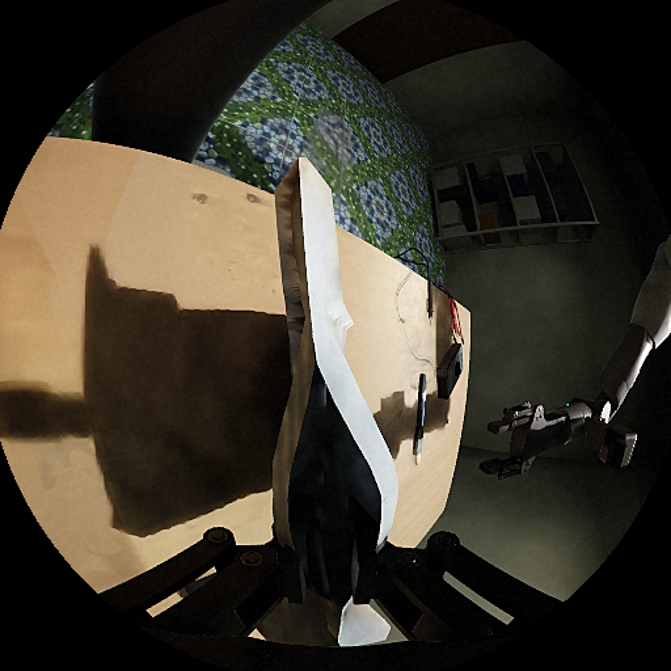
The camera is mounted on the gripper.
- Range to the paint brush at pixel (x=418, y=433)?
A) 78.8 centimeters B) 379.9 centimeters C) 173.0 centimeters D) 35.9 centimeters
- D
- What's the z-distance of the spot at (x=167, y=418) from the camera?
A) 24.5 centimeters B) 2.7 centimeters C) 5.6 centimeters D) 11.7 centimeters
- D
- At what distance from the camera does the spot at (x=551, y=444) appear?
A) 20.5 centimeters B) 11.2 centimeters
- A
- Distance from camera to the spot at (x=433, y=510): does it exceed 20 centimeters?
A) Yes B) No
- A
